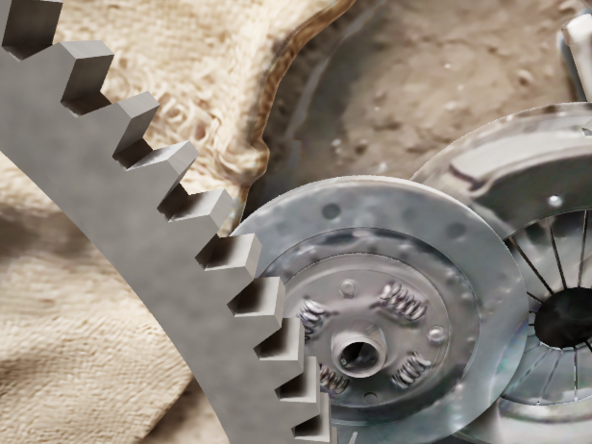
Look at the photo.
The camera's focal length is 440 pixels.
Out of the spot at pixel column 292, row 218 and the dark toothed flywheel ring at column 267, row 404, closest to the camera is the dark toothed flywheel ring at column 267, row 404.
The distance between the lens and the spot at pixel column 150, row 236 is two inches.
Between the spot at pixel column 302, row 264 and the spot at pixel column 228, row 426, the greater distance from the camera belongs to the spot at pixel column 302, row 264.
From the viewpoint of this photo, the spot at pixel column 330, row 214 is nine inches away.
